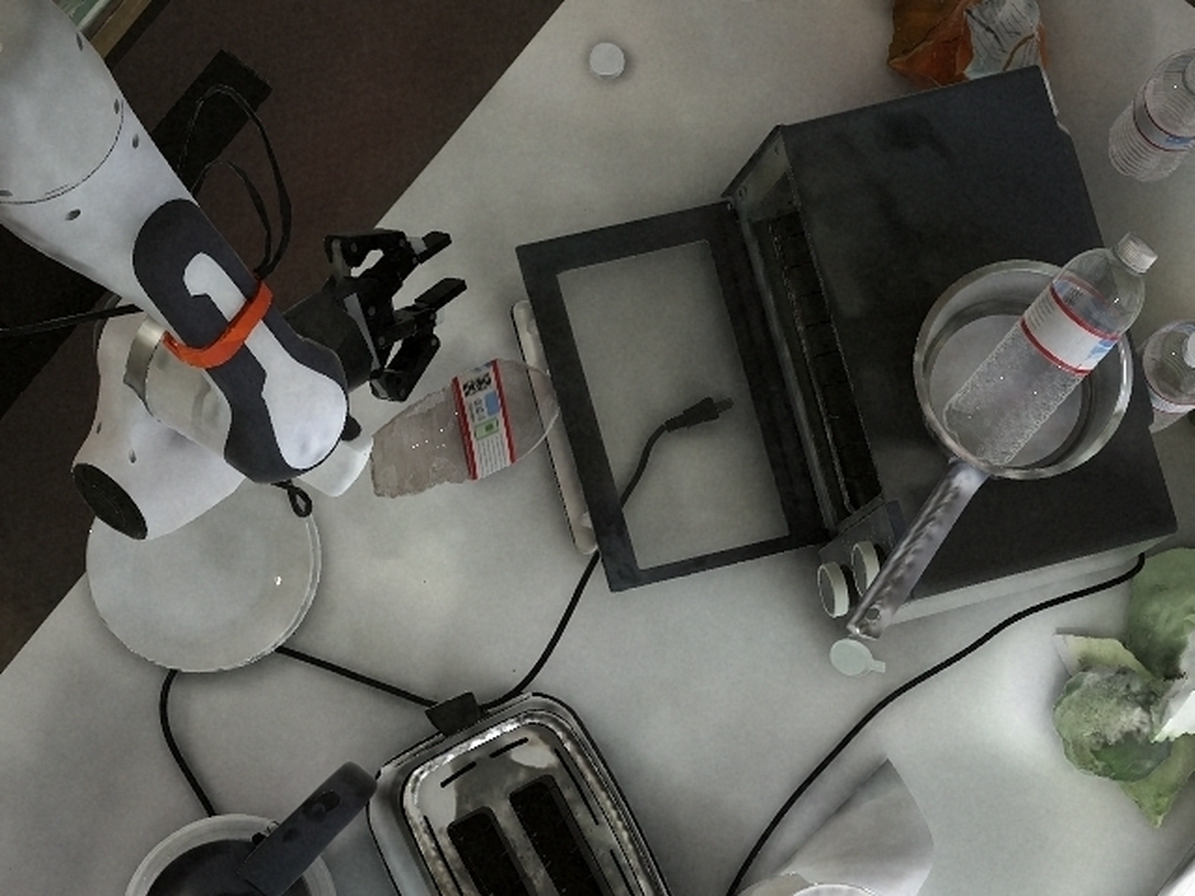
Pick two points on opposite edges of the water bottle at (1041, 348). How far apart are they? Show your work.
Physical size ~ 6.1 cm
Opposite edges: (1013, 324), (1080, 382)
Apparent size = sqrt((1080 - 1013)**2 + (382 - 324)**2) = 89 px
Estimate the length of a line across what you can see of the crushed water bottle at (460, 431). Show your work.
Physical size ~ 7.6 cm
Opposite edges: (441, 388), (481, 477)
Apparent size = sqrt((481 - 441)**2 + (477 - 388)**2) = 98 px
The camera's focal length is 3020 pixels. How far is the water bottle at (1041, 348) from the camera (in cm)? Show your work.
Depth = focal length * physical size / apparent size = 3020 * 6.1 / 89 = 207.0 cm
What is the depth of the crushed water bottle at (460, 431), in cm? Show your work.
Depth = focal length * physical size / apparent size = 3020 * 7.6 / 98 = 234.2 cm
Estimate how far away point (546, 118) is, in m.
2.398
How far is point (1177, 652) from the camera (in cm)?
230.8
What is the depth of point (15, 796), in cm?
228.3
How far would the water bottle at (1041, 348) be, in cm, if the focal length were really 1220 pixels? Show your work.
Depth = focal length * physical size / apparent size = 1220 * 6.1 / 89 = 83.6 cm
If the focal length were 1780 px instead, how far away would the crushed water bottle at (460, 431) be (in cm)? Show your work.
Depth = focal length * physical size / apparent size = 1780 * 7.6 / 98 = 138.0 cm
